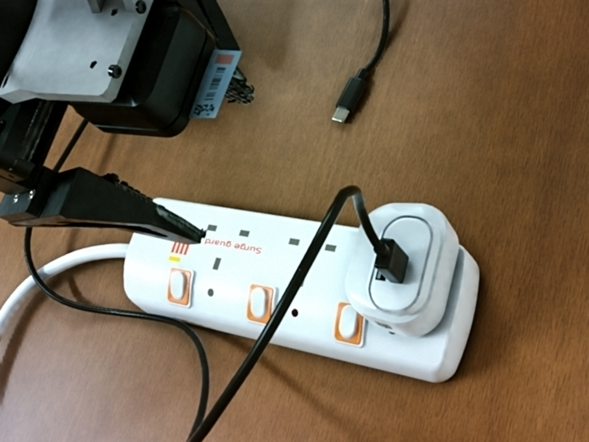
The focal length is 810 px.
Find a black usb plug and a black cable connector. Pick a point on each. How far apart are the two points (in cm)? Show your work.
Black usb plug: at (395, 270), depth ~ 35.4 cm
Black cable connector: at (343, 103), depth ~ 48.3 cm
Difference in the image plane ~ 9.3 cm
Depth difference = 48.3 - 35.4 = 12.9 cm
Total distance = sqrt(difference in the image plane**2 + depth difference**2) = sqrt(9.3**2 + 12.9**2) = 15.9 cm
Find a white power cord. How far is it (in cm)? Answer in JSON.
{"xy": [113, 248], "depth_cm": 50.3}
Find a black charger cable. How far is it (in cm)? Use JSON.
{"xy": [353, 191], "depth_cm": 29.0}
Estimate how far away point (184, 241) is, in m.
0.369
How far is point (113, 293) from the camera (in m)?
0.509
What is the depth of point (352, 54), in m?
0.503
